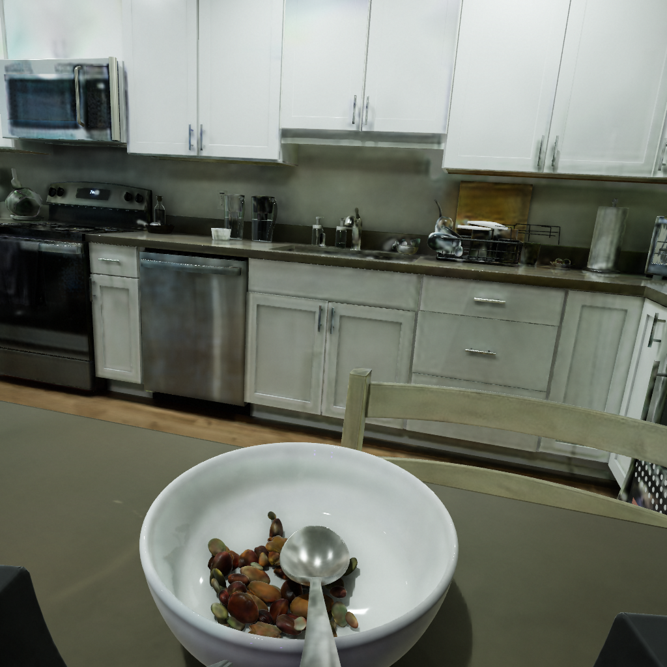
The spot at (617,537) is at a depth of 38.1 cm.
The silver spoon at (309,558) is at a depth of 29.4 cm.
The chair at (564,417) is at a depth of 61.3 cm.
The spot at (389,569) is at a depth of 29.2 cm.
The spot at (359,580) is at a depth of 28.9 cm.
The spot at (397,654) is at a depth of 21.1 cm.
